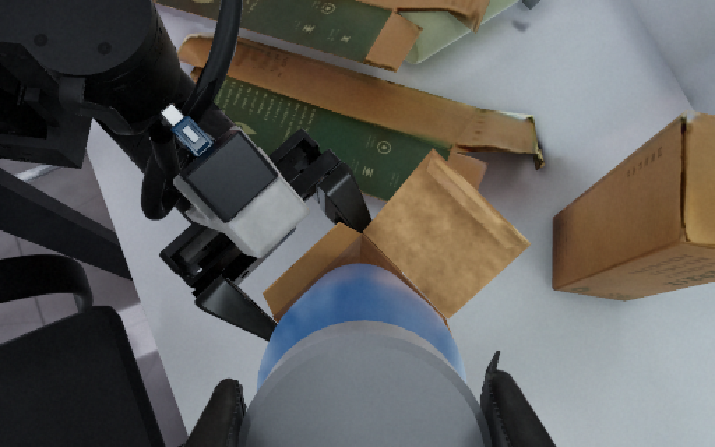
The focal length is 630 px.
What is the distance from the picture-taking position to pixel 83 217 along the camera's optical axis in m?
0.97

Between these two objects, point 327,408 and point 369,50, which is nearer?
point 327,408

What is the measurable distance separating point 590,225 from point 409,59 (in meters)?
0.21

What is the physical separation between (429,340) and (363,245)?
197mm

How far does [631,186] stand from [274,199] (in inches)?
9.34

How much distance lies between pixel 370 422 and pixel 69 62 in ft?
0.74

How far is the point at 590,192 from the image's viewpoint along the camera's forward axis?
1.474 ft

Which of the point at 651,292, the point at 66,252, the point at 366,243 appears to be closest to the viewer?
the point at 366,243

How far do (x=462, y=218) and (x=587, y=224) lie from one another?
204mm

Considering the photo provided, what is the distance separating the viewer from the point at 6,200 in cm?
71.7

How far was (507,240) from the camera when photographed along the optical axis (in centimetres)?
25.8

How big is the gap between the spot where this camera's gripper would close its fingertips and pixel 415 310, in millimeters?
37

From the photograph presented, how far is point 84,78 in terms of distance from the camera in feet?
0.88

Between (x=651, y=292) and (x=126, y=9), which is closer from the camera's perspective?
(x=126, y=9)

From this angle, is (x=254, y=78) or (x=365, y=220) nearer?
(x=365, y=220)

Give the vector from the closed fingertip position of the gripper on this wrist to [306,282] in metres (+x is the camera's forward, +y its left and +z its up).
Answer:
(0.184, 0.026, 0.003)

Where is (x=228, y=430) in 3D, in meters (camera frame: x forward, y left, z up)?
(0.101, 0.021, -0.033)

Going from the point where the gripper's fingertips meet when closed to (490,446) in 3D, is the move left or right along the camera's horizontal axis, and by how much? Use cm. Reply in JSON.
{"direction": "right", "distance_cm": 2.1}

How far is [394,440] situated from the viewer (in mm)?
105

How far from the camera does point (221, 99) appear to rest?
1.650ft

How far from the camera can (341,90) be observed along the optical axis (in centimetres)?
52.0

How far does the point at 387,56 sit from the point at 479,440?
41.0 cm

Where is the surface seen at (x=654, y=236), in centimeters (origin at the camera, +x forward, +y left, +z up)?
(34.4, -16.2, -0.7)

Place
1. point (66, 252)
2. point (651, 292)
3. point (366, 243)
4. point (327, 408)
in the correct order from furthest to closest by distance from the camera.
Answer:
point (66, 252)
point (651, 292)
point (366, 243)
point (327, 408)

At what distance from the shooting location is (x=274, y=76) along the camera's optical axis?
0.51 m

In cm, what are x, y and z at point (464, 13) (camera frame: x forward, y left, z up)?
(49.7, -8.4, 16.6)
